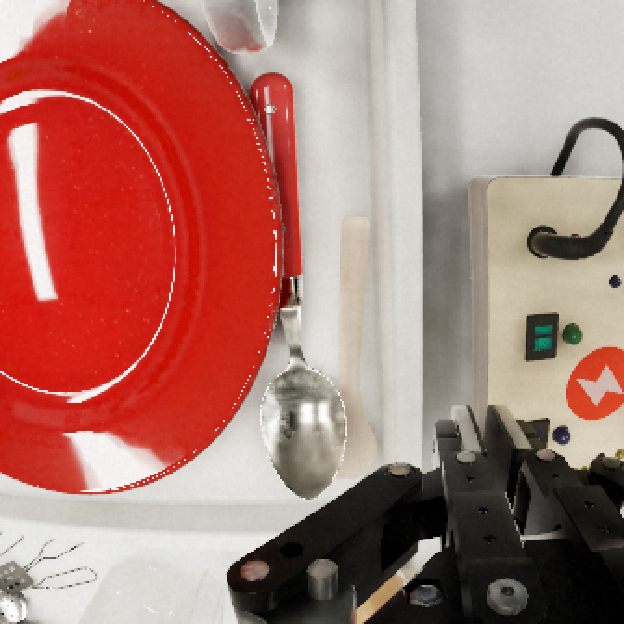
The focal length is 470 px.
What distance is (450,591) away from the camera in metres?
0.07

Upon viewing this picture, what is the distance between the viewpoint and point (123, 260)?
0.689ft

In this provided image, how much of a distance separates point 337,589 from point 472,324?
162mm

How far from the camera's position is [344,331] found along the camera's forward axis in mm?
217

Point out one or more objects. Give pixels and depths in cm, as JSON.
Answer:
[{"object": "red plate", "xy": [21, 303], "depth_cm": 21.8}, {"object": "wooden spoon", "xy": [355, 255], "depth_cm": 20.6}]

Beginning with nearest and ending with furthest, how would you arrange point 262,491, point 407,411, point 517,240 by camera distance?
1. point 517,240
2. point 407,411
3. point 262,491

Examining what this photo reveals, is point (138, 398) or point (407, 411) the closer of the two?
point (407, 411)

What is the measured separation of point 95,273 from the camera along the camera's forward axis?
0.21 m

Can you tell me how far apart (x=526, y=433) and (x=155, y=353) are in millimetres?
169

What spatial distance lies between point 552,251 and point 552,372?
0.210 ft

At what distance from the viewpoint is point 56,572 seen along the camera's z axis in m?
0.29

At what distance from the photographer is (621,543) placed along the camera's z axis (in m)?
0.07

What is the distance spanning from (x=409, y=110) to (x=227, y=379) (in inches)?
5.27

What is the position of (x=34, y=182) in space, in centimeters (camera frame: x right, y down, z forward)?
(-13.6, -6.5, 19.9)

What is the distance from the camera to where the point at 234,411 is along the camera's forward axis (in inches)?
8.11

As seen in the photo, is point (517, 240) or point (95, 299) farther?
point (95, 299)

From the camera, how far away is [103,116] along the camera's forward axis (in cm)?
19.1

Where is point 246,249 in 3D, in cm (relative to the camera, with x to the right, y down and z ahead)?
(-2.7, -2.5, 18.9)
